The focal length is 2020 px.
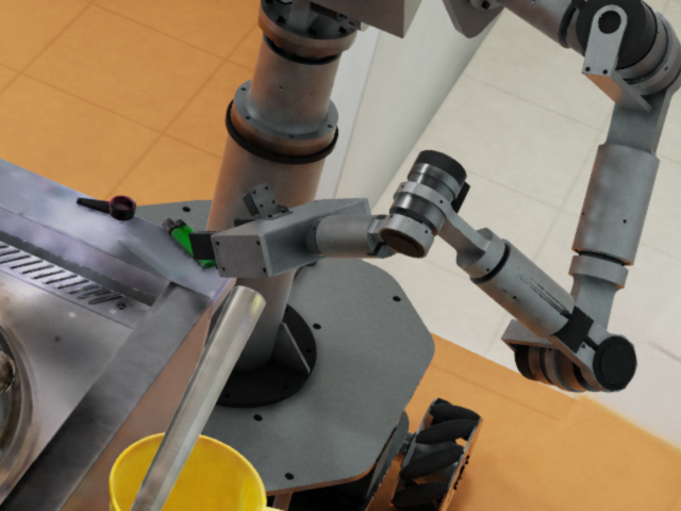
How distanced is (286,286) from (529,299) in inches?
31.06

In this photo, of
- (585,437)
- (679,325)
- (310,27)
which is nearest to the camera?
(310,27)

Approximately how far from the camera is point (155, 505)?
1.749m

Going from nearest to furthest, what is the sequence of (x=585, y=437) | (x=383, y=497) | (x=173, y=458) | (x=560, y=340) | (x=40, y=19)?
1. (x=173, y=458)
2. (x=560, y=340)
3. (x=383, y=497)
4. (x=585, y=437)
5. (x=40, y=19)

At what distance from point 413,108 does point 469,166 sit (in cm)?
24.2

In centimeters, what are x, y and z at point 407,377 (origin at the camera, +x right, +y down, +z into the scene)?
(9.4, 17.1, 284.1)

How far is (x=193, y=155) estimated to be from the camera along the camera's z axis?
142.79 inches

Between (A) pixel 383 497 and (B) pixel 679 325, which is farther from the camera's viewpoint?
(B) pixel 679 325

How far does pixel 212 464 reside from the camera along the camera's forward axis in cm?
192.5

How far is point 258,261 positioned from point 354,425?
0.814 meters

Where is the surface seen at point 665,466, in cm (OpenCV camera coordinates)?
(52.8, 34.3, 328.2)

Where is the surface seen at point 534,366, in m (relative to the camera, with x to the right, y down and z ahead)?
(0.201, 0.115, 2.093)

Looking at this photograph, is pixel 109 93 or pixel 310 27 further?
pixel 109 93

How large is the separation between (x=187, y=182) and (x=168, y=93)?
0.859ft

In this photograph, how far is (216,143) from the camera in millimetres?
3672

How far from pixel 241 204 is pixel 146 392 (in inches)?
24.39

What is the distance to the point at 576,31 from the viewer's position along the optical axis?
2018 mm

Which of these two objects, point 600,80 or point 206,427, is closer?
point 600,80

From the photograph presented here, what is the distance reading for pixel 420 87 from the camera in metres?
3.591

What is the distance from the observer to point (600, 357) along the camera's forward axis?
2.018 meters

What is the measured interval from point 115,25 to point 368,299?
3.814 feet

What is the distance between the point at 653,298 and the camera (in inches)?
142.27

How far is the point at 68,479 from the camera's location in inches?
74.41
